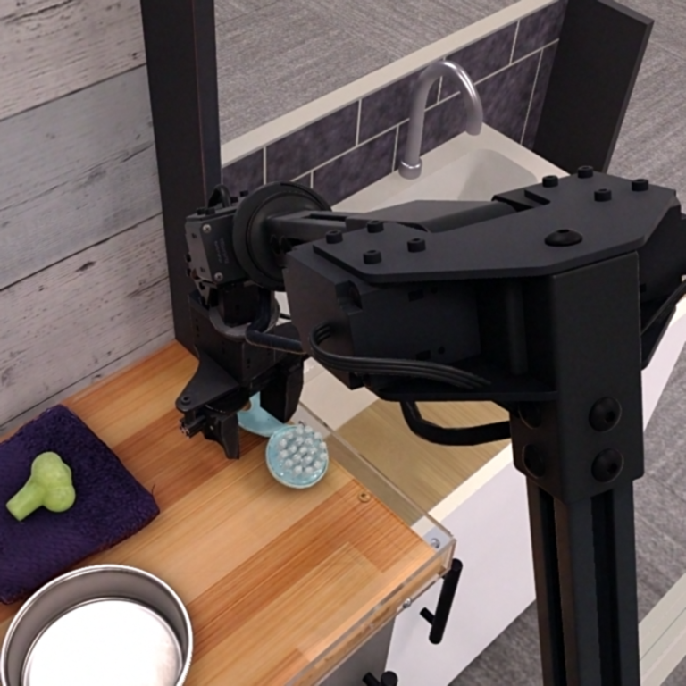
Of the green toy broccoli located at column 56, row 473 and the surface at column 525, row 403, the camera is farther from the green toy broccoli located at column 56, row 473.
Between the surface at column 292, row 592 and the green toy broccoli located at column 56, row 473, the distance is 6.1 inches.
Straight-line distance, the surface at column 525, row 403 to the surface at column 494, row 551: 28.3 inches.
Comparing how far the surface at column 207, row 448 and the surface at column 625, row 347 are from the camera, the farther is the surface at column 207, row 448.
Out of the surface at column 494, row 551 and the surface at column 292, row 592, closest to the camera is the surface at column 292, row 592.
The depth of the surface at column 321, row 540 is 23.6 inches.
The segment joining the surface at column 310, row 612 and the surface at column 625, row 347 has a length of 15.0 inches.
